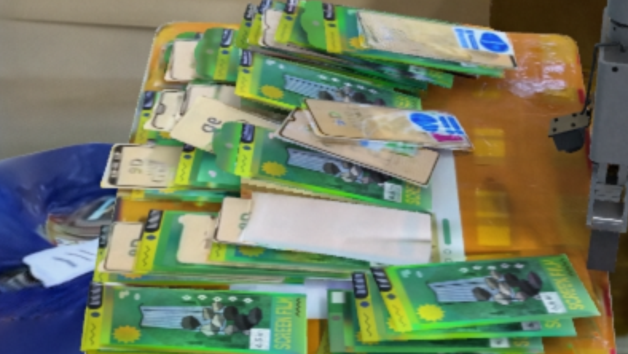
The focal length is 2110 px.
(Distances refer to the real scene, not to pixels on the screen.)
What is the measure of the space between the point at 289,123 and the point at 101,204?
1.034 meters

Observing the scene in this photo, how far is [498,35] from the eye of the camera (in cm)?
221.2

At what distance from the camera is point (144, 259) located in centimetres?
191.5

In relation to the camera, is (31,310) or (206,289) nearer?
(206,289)

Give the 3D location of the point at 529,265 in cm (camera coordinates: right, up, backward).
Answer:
(19.5, -8.0, -190.0)

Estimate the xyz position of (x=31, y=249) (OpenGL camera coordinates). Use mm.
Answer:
(-388, -99, -2904)

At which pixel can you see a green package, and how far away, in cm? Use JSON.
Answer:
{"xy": [490, 286], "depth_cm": 186.7}

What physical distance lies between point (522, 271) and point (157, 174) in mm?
376

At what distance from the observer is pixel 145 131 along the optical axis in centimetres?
209.0

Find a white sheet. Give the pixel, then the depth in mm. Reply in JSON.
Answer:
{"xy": [300, 222], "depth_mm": 1948}

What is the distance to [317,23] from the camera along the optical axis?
2163 mm

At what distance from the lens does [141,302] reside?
1850 mm

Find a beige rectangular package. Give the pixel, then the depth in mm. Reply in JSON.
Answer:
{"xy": [397, 27], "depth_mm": 2182}

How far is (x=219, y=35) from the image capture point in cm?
222.4

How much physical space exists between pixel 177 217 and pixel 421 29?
1.237ft

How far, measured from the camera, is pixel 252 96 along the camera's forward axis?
207.5 centimetres

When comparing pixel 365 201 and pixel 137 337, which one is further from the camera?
pixel 365 201

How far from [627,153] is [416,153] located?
393 millimetres

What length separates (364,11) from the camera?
2194mm
